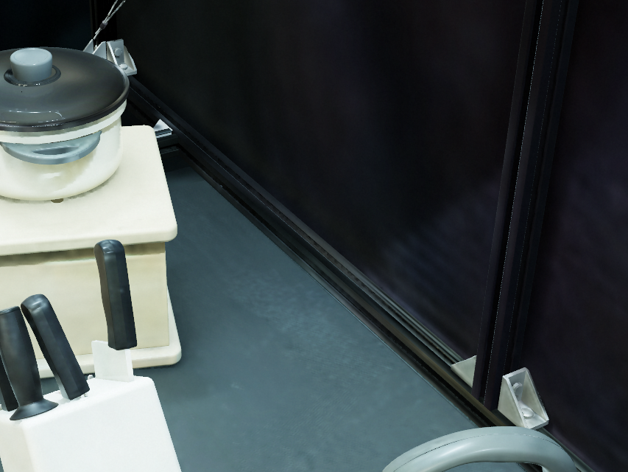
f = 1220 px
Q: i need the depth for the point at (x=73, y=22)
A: 1190 millimetres
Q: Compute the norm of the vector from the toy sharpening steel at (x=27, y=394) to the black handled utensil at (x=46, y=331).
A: 32 millimetres
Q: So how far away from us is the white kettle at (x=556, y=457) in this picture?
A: 608 millimetres
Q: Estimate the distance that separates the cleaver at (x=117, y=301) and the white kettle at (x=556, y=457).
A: 232 millimetres
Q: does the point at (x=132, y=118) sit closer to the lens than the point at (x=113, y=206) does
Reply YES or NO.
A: NO
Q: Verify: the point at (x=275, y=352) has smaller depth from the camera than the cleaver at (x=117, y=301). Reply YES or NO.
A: NO
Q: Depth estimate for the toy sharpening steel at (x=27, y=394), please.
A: 591 millimetres
